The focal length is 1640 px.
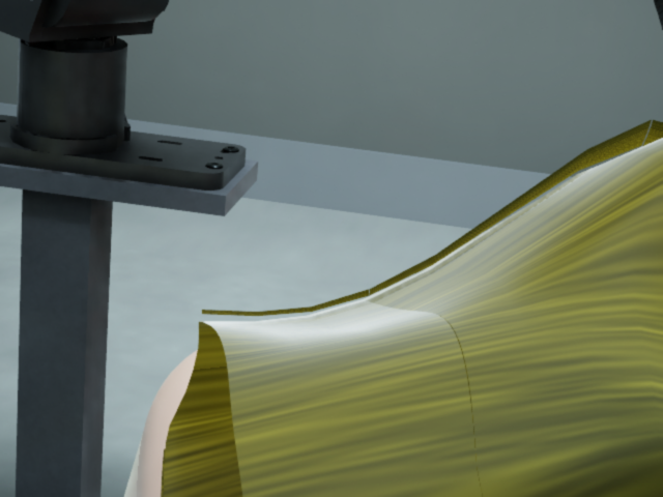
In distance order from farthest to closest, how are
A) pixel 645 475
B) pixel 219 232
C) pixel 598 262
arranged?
pixel 219 232
pixel 598 262
pixel 645 475

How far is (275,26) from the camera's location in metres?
2.27

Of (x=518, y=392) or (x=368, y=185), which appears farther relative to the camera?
(x=368, y=185)

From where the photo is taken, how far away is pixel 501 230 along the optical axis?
1.415 feet

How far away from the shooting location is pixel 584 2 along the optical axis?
2.18m

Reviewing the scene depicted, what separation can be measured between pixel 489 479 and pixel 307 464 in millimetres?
38

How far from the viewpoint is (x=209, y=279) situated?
2.00 m

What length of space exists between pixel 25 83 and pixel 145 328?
913 mm

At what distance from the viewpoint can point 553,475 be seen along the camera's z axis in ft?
1.06

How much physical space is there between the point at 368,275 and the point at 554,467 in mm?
1735

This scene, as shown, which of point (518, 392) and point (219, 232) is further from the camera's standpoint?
point (219, 232)

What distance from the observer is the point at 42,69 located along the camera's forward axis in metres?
0.92

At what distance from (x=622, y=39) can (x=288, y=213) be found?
513 millimetres

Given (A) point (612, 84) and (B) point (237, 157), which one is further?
(A) point (612, 84)

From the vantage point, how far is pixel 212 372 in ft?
1.35

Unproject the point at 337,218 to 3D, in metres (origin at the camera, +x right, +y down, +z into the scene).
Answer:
(0.008, -0.041, 2.282)

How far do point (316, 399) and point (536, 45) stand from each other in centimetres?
193.4

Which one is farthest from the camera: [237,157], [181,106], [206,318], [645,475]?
[181,106]

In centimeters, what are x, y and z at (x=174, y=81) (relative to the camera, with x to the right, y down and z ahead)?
(-22.3, -23.8, 232.5)

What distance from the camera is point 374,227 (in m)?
2.26

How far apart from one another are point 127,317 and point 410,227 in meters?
0.55

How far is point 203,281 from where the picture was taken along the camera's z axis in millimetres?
1992

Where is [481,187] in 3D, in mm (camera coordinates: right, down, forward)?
(208, -84, 2272)
